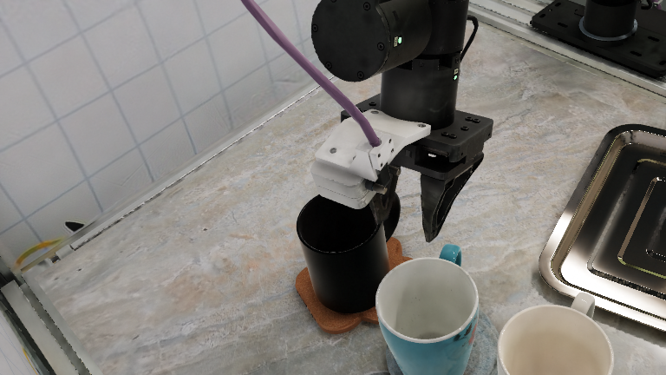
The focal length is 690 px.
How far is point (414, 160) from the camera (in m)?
0.502
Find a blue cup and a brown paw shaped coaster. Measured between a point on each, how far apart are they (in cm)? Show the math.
Blue cup: pixel (424, 342), depth: about 52.8 cm
Brown paw shaped coaster: pixel (302, 286), depth: about 71.4 cm
Offset across the image: about 10.3 cm
Depth offset = 71.4 - 52.8 = 18.6 cm
Straight-line distance = sqrt(offset across the image^2 + depth offset^2) = sqrt(10.3^2 + 18.6^2) = 21.3 cm
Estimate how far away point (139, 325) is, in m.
0.720
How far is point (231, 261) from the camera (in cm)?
76.2
